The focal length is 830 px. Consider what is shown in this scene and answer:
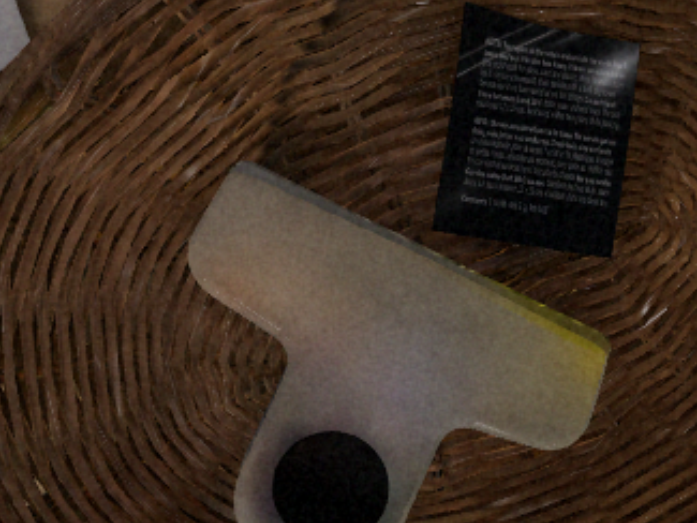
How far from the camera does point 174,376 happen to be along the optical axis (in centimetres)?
19.1

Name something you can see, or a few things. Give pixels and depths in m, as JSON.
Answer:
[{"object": "small black packet", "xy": [526, 118], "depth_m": 0.168}, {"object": "wicker basket", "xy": [650, 191], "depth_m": 0.181}, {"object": "white bag clip", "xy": [374, 292], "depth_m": 0.160}]

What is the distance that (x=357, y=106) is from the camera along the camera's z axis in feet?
0.586

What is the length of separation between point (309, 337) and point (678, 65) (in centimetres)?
10.0

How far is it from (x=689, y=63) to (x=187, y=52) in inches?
4.27

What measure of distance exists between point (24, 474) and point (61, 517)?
0.013 meters

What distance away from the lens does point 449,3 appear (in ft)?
0.519

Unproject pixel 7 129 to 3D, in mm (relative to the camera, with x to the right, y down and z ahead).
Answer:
(-59, -22, 134)

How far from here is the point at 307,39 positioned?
16.1 cm

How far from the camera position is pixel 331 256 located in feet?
0.531

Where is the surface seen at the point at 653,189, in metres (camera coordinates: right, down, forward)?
(0.070, -0.016, 0.181)

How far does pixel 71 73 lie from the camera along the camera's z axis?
5.34 inches

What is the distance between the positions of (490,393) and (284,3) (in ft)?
0.274

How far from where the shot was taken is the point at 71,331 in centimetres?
17.8

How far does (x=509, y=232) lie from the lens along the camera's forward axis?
0.170m
